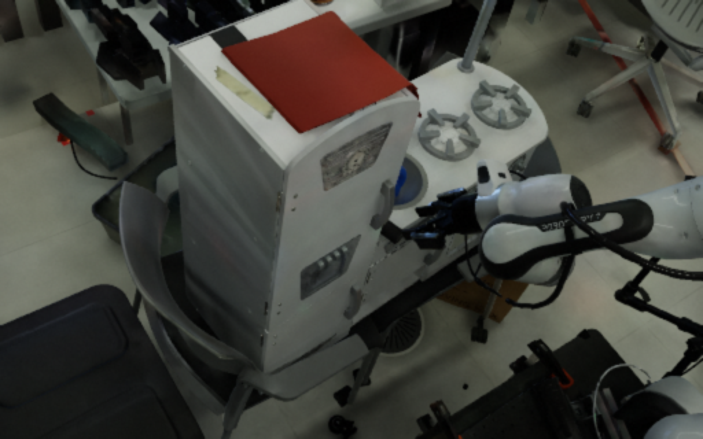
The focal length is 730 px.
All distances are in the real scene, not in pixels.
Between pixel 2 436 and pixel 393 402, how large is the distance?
41.27 inches

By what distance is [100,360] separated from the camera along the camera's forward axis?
1.81m

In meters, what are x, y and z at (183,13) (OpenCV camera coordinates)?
(-0.455, -0.558, 1.975)

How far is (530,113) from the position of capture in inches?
65.16

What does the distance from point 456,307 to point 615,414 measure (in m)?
1.04

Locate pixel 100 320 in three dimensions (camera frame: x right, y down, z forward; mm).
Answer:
(-642, 258, 1872)

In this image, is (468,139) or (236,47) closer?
(236,47)

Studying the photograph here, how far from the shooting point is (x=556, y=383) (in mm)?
1386

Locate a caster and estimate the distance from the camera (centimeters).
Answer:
(335, 425), 207.9 centimeters

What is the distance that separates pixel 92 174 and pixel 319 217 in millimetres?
1534

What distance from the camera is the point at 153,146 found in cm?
258.7

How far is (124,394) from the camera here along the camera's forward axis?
1774 mm

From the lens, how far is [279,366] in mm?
1551

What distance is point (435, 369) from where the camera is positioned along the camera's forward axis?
2.25m

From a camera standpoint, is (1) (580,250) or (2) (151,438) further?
(2) (151,438)

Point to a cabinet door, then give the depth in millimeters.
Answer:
[310, 264], 1265 millimeters

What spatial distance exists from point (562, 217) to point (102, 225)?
1.72 m

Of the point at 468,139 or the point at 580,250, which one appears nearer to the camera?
the point at 580,250

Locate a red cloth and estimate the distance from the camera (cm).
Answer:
(335,63), 112.4 cm

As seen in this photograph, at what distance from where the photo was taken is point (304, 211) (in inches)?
43.41
